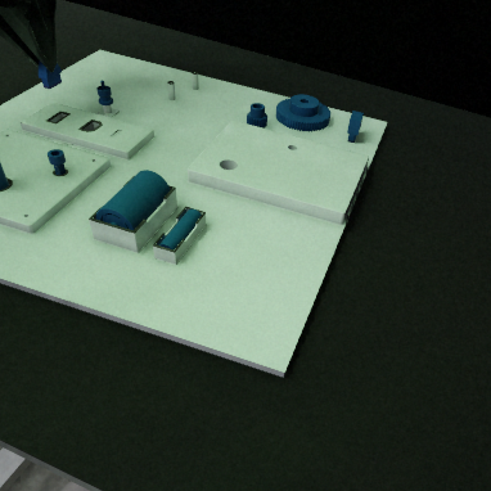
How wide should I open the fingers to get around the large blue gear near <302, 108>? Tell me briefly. The large blue gear near <302, 108> is approximately 6.1cm in width.
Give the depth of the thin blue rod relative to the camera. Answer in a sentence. The photo places the thin blue rod at a depth of 38.5cm.
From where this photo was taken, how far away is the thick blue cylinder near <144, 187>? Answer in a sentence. The distance between the lens and the thick blue cylinder near <144, 187> is 37.8cm.
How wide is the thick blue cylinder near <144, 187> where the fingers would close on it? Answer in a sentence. The physical width of the thick blue cylinder near <144, 187> comes out to 2.9cm.
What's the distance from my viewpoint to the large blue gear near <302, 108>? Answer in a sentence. The estimated depth of the large blue gear near <302, 108> from the camera is 52.7cm.
